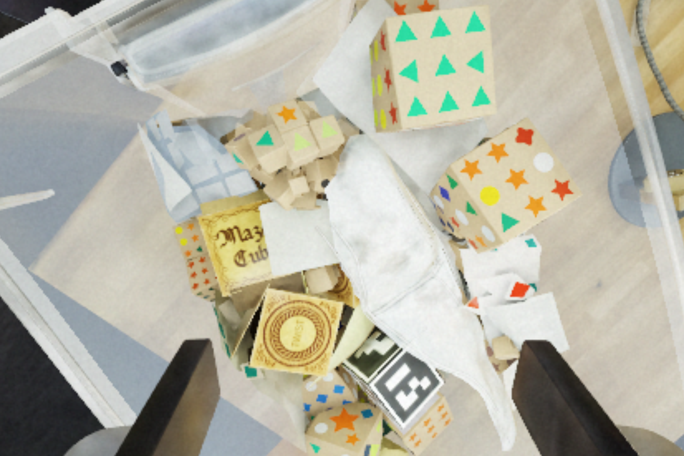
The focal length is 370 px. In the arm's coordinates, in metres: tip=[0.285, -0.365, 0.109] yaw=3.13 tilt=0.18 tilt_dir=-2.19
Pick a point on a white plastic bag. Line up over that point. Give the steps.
White plastic bag: pixel (393, 231)
Spot straight below the gripper: (333, 235)
Offset right in the picture: about 0.036 m
Offset up in the picture: about 0.005 m
Picture right, in the arm's axes = (cos(yaw), sin(yaw)) = (cos(3.13), sin(3.13)) = (-1.000, 0.012)
Picture up, in the arm's axes = (-sin(yaw), cos(yaw)) = (-0.012, -1.000)
Move = offset right * picture right + offset up * picture up = 0.036 * (-1.000, 0.012) + 0.005 * (-0.012, -1.000) = (-0.036, -0.005) m
New position = tip + move = (0.285, -0.365) + (-0.036, -0.005) = (0.249, -0.370) m
Distance to move = sqrt((-0.036)^2 + (-0.005)^2) = 0.036 m
Lined up before the move (within 0.02 m)? 0.036 >= 0.02, so no
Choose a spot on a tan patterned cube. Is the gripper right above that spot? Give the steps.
Tan patterned cube: pixel (492, 209)
Spot straight below the gripper: (333, 235)
Offset right in the picture: about 0.091 m
Offset up in the picture: about 0.021 m
Picture right, in the arm's axes = (cos(yaw), sin(yaw)) = (cos(3.13), sin(3.13)) = (-1.000, 0.012)
Picture up, in the arm's axes = (-sin(yaw), cos(yaw)) = (-0.012, -1.000)
Move = offset right * picture right + offset up * picture up = 0.091 * (-1.000, 0.012) + 0.021 * (-0.012, -1.000) = (-0.091, -0.020) m
New position = tip + move = (0.285, -0.365) + (-0.091, -0.020) = (0.194, -0.385) m
Distance to move = sqrt((-0.091)^2 + (-0.020)^2) = 0.093 m
Lined up (within 0.02 m)? 0.093 >= 0.02, so no
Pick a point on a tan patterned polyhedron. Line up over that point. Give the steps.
Tan patterned polyhedron: pixel (330, 451)
Spot straight below the gripper: (333, 235)
Offset right in the picture: about -0.001 m
Offset up in the picture: about -0.212 m
Picture right, in the arm's axes = (cos(yaw), sin(yaw)) = (cos(3.13), sin(3.13)) = (-1.000, 0.012)
Picture up, in the arm's axes = (-sin(yaw), cos(yaw)) = (-0.012, -1.000)
Move = offset right * picture right + offset up * picture up = -0.001 * (-1.000, 0.012) + (-0.212) * (-0.012, -1.000) = (0.004, 0.212) m
New position = tip + move = (0.285, -0.365) + (0.004, 0.212) = (0.289, -0.153) m
Distance to move = sqrt(0.004^2 + 0.212^2) = 0.212 m
Lined up before the move (within 0.02 m)? 0.212 >= 0.02, so no
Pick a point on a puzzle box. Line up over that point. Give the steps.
Puzzle box: pixel (287, 345)
Spot straight below the gripper: (333, 235)
Offset right in the picture: about -0.033 m
Offset up in the picture: about -0.085 m
Picture right, in the arm's axes = (cos(yaw), sin(yaw)) = (cos(3.13), sin(3.13)) = (-1.000, 0.012)
Picture up, in the arm's axes = (-sin(yaw), cos(yaw)) = (-0.012, -1.000)
Move = offset right * picture right + offset up * picture up = -0.033 * (-1.000, 0.012) + (-0.085) * (-0.012, -1.000) = (0.034, 0.085) m
New position = tip + move = (0.285, -0.365) + (0.034, 0.085) = (0.319, -0.280) m
Distance to move = sqrt(0.034^2 + 0.085^2) = 0.092 m
Lined up before the move (within 0.02 m)? 0.092 >= 0.02, so no
